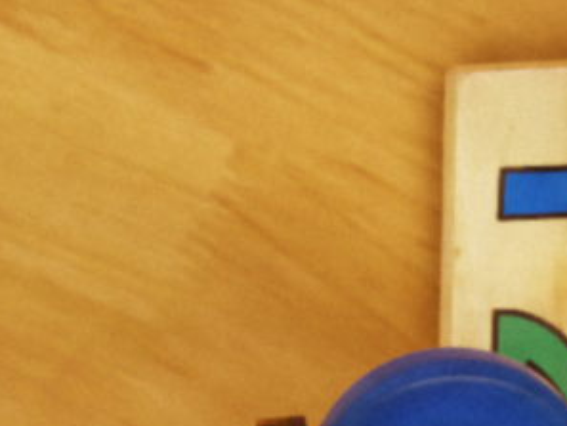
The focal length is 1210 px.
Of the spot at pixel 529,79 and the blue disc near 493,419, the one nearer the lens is the blue disc near 493,419.
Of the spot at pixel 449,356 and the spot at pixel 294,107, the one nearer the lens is the spot at pixel 449,356.
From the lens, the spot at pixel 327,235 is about 23.9 cm away.
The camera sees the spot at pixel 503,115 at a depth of 22.4 cm.
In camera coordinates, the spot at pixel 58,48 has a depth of 22.5 cm.
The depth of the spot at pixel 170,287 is 23.8 cm.
